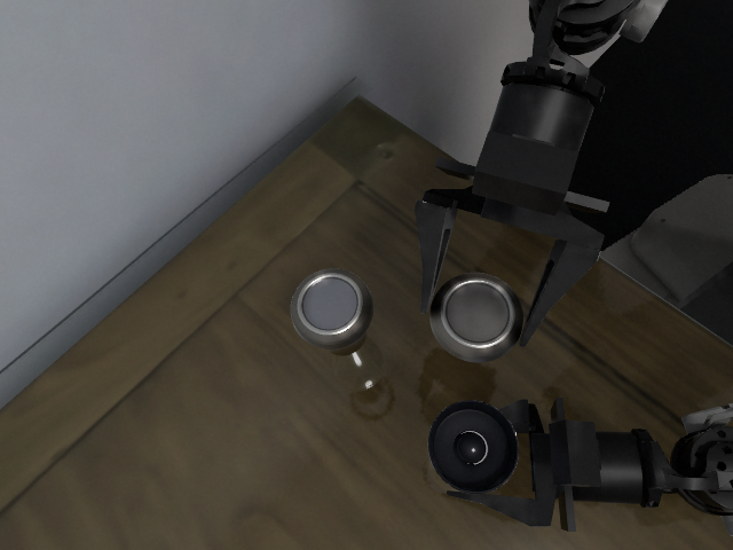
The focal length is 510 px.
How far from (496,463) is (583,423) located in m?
0.07

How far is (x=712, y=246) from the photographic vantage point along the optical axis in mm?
970

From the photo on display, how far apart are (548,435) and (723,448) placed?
0.13m

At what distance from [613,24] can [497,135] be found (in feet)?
0.38

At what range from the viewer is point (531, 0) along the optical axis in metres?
0.29

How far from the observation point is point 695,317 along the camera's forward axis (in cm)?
84.8

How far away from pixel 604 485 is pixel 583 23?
0.34 meters

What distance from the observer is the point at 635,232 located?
1.17 metres

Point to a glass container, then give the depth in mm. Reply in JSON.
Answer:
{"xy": [486, 446], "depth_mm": 353}

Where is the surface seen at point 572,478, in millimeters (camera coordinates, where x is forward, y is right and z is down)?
(346, 139, 137)

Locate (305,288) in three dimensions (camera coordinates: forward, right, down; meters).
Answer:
(0.390, -0.046, 0.010)

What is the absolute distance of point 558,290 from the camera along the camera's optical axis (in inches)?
12.24

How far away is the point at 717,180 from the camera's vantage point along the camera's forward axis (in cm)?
107.6

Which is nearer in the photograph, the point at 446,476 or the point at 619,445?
the point at 446,476

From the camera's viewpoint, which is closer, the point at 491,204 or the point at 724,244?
the point at 491,204

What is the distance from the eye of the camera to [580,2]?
0.911ft

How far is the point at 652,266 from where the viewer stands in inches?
44.10
